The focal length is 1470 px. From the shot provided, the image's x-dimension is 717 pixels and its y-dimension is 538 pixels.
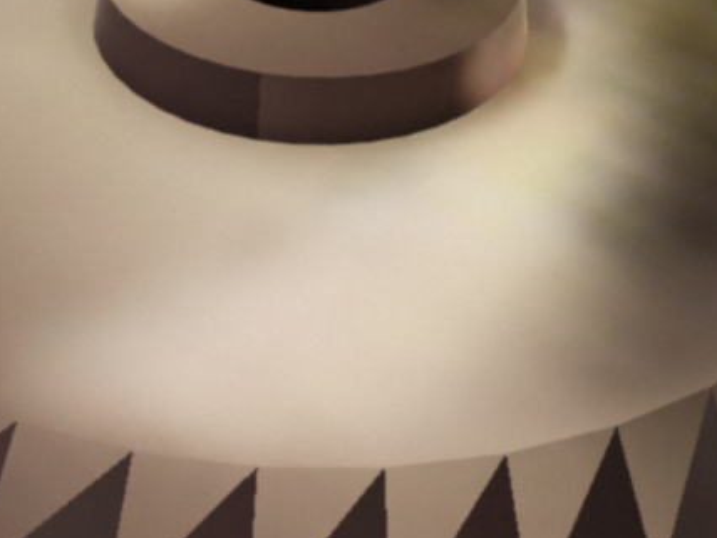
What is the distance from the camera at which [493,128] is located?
0.202 ft

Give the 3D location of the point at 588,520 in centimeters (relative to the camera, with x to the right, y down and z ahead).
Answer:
(0.8, 0.8, 5.0)

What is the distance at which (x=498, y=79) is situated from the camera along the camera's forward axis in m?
0.063

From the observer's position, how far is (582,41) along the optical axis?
0.067m

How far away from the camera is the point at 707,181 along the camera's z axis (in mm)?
60

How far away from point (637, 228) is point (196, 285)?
17 millimetres

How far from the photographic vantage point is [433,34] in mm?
61

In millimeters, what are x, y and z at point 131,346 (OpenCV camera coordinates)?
(-8, 3, 52)

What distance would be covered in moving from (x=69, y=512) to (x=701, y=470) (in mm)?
22

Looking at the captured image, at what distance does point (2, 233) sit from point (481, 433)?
20 mm

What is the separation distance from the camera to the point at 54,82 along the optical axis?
6.2 cm

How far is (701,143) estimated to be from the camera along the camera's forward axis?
62 mm

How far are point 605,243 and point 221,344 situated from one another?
0.051 feet

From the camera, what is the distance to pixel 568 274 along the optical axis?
0.182 ft

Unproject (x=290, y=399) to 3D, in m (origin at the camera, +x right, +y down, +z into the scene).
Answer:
(-0.002, 0.004, 0.050)

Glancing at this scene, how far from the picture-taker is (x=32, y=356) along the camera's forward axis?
51 mm
